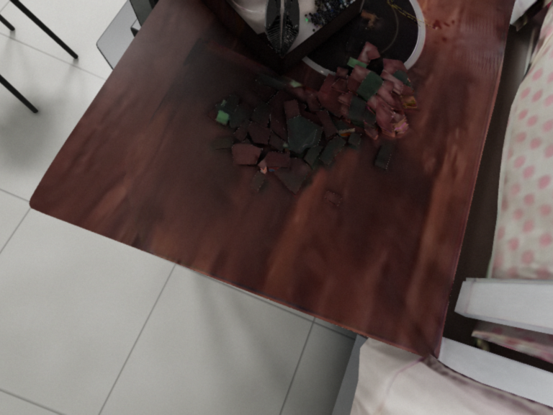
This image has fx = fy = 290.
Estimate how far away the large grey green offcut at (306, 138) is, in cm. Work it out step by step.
Real size: about 6.0 cm
Endpoints: (288, 129), (318, 144)
Size in pixels = sqrt((318 - 288)^2 + (144 - 129)^2) = 34 px
Depth = focal length * real size / size in pixels = 290 * 6.0 / 34 = 51.2 cm
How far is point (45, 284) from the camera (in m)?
1.089
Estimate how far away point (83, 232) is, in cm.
114.7
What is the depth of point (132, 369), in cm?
106.5
